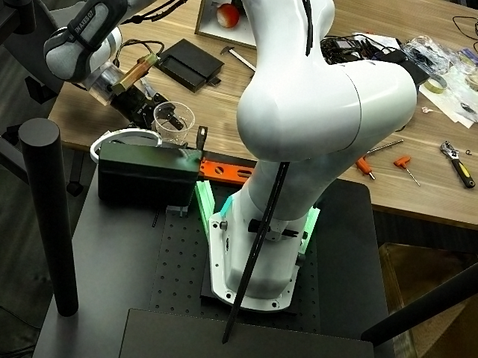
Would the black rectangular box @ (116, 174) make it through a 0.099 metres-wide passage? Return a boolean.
False
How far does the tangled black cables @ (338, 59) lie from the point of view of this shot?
1.48 metres.
